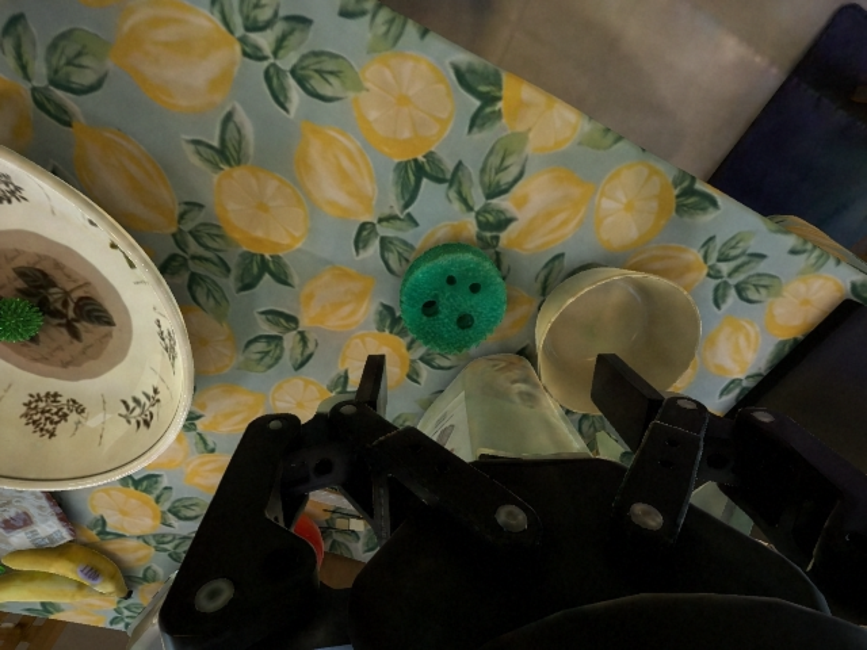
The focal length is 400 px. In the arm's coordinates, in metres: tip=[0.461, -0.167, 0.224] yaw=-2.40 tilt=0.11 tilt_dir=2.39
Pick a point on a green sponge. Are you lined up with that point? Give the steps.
Green sponge: pixel (457, 267)
Where the gripper would land: (446, 236)
Gap right in the picture: about 0.006 m
Gap up in the picture: about -0.017 m
Picture right, in the arm's axes = (cos(yaw), sin(yaw)) = (cos(-2.40), sin(-2.40)) = (-0.737, -0.675)
Picture up, in the arm's axes = (-sin(yaw), cos(yaw)) = (0.675, -0.737)
Move = gap right * picture right + gap up * picture up = 0.006 * (-0.737, -0.675) + (-0.017) * (0.675, -0.737) = (-0.016, 0.008) m
Goal = tip + move = (0.461, -0.167) + (-0.016, 0.008) = (0.445, -0.159) m
Length of the move = sqrt((-0.016)^2 + 0.008^2) = 0.018 m
Lined up (within 0.02 m)? 0.018 < 0.02, so yes
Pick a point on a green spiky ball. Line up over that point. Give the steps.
Green spiky ball: pixel (25, 324)
Where the gripper would land: (446, 236)
Gap right in the picture: about -0.370 m
Gap up in the picture: about -0.069 m
Picture right, in the arm's axes = (cos(yaw), sin(yaw)) = (cos(-2.40), sin(-2.40)) = (-0.737, -0.675)
Picture up, in the arm's axes = (-sin(yaw), cos(yaw)) = (0.675, -0.737)
Move = gap right * picture right + gap up * picture up = -0.370 * (-0.737, -0.675) + (-0.069) * (0.675, -0.737) = (0.226, 0.301) m
Goal = tip + move = (0.461, -0.167) + (0.226, 0.301) = (0.687, 0.134) m
Length of the move = sqrt(0.226^2 + 0.301^2) = 0.376 m
Lined up before the move (within 0.02 m)? 0.376 >= 0.02, so no
